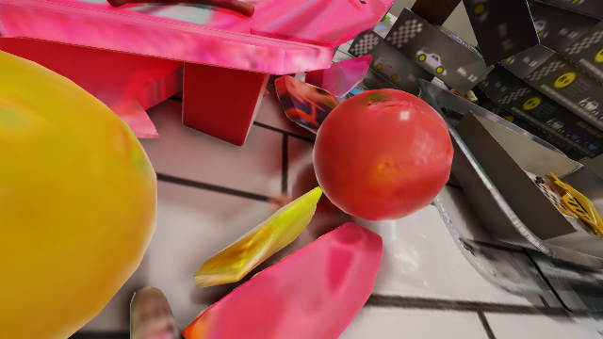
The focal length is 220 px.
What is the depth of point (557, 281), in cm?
17.2
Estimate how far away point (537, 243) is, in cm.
13.8
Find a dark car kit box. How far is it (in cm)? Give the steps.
Pixel: (440, 54)
Edges: (395, 21), (481, 79)
Span in the image = sqrt((481 - 395)^2 + (79 - 21)^2) = 104 px
True span: about 12.5 cm
Depth = focal length * true span / span in the image = 220 * 12.5 / 104 = 26.4 cm
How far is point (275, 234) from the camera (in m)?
0.07
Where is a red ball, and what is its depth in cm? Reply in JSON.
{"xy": [409, 138], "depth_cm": 8.3}
